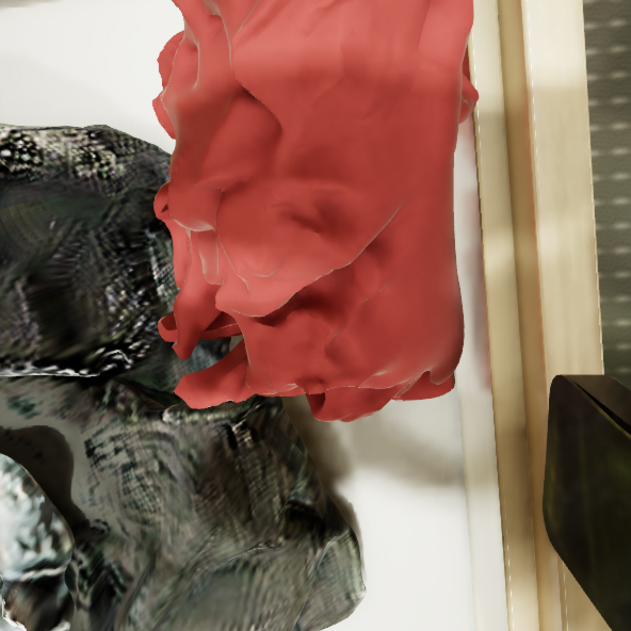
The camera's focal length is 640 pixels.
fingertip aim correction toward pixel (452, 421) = 12.2 centimetres to the right, then 13.4 centimetres down
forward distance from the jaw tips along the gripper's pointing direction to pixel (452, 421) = 28.5 centimetres
